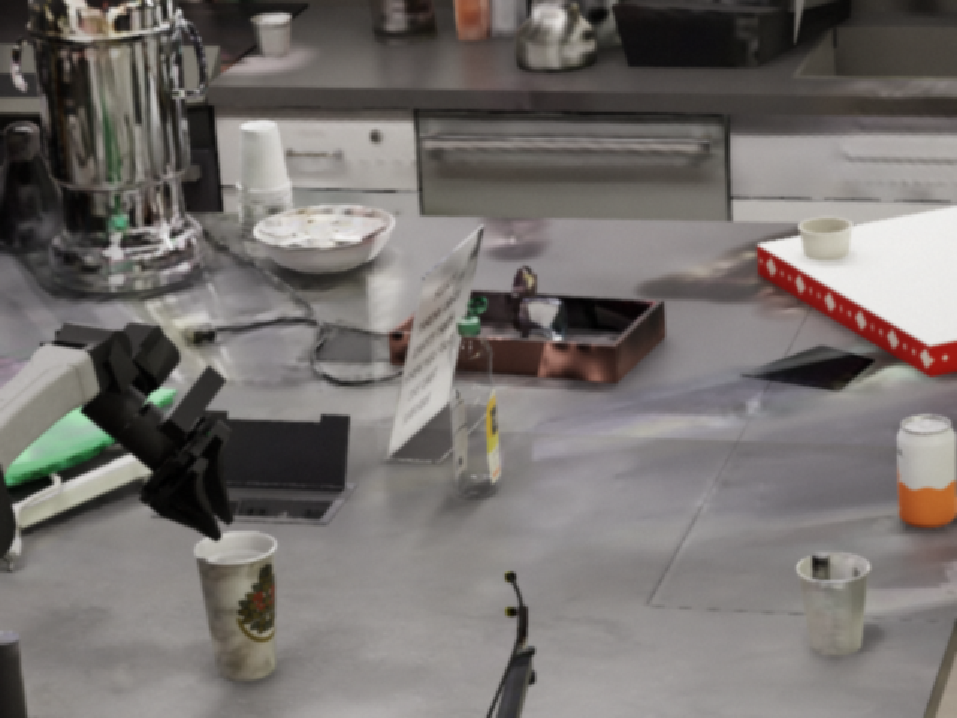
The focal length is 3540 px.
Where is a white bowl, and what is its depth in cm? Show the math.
Location: (361, 250)
Opposite edges: (257, 239), (388, 239)
Apparent size = 388 - 257 = 131 px
Real size ≈ 19.3 cm
Depth = focal length · real size / apparent size = 3540 · 19.3 / 131 = 521.5 cm
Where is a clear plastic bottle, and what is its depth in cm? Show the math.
Location: (486, 477)
Opposite edges: (468, 314), (478, 496)
Apparent size = √((478 - 468)² + (496 - 314)²) = 182 px
Real size ≈ 22.6 cm
Depth = focal length · real size / apparent size = 3540 · 22.6 / 182 = 439.6 cm
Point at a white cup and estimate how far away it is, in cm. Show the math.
Location: (833, 608)
Opposite edges: (803, 604), (865, 604)
Apparent size = 865 - 803 = 62 px
Real size ≈ 6.7 cm
Depth = focal length · real size / apparent size = 3540 · 6.7 / 62 = 382.5 cm
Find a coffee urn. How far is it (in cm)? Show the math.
Location: (108, 135)
Opposite edges: (116, 38), (139, 289)
Apparent size = √((139 - 116)² + (289 - 38)²) = 252 px
Real size ≈ 37.5 cm
Depth = focal length · real size / apparent size = 3540 · 37.5 / 252 = 526.8 cm
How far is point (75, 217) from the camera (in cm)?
521.4
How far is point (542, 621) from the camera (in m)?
3.99
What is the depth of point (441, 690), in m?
3.83
